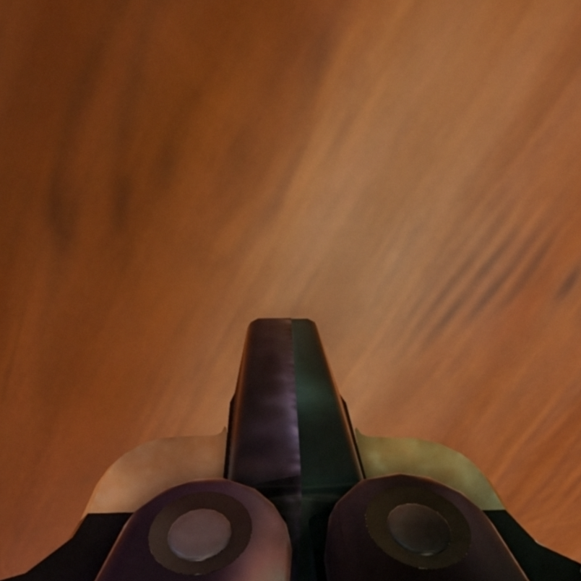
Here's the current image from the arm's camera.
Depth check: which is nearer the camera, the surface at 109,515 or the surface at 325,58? The surface at 109,515
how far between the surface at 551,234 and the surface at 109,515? 112 millimeters
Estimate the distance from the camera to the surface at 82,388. 123 millimeters
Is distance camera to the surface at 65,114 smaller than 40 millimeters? Nope
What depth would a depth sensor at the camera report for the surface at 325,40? 99 millimeters
